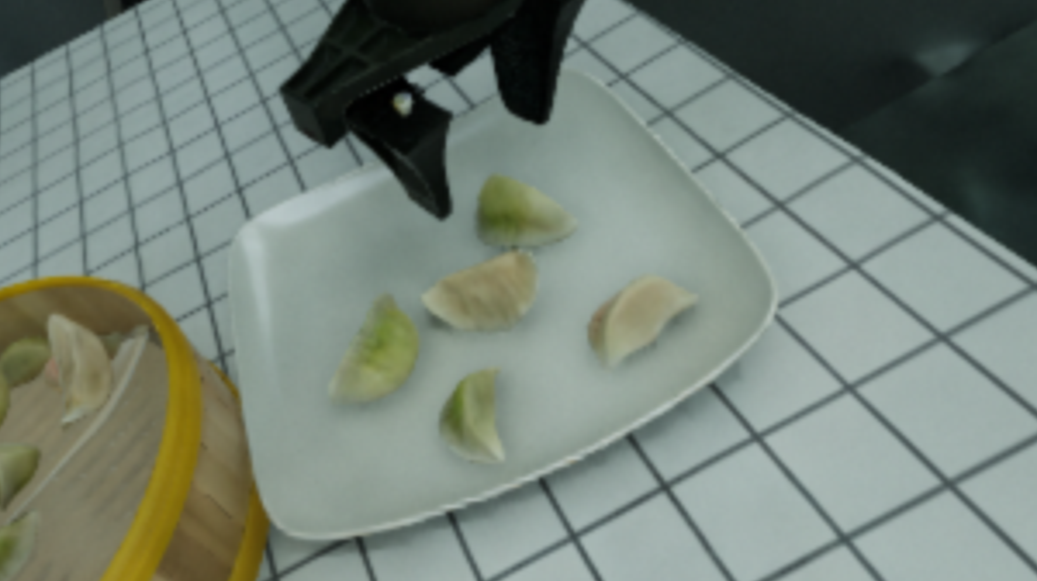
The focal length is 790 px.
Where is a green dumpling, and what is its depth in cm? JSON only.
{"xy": [523, 219], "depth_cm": 38.4}
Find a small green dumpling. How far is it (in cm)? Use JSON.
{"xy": [471, 423], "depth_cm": 31.8}
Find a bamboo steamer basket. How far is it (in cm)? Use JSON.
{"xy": [167, 551], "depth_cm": 29.1}
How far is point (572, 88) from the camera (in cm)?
43.2
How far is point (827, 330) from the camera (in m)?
0.316
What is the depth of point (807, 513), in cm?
27.5
